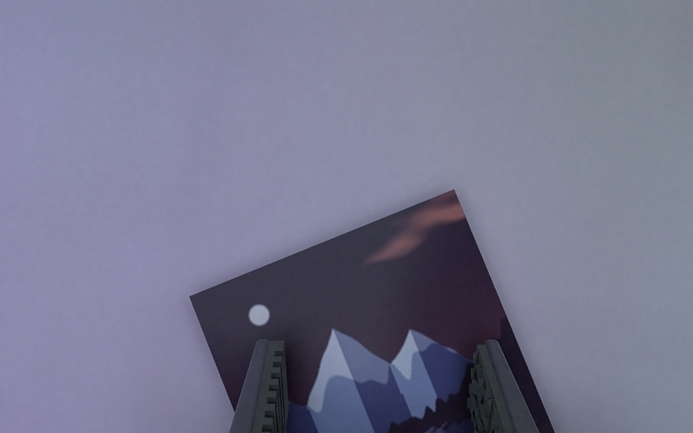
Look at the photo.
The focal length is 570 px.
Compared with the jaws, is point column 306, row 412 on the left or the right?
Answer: left
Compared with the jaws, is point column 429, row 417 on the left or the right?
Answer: right
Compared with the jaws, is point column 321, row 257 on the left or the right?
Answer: left
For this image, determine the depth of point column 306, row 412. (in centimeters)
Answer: 17.6 centimeters
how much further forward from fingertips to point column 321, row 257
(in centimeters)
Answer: 3.5 centimeters
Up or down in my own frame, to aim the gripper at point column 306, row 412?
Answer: down
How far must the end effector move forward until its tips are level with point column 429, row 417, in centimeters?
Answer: 1.1 centimeters
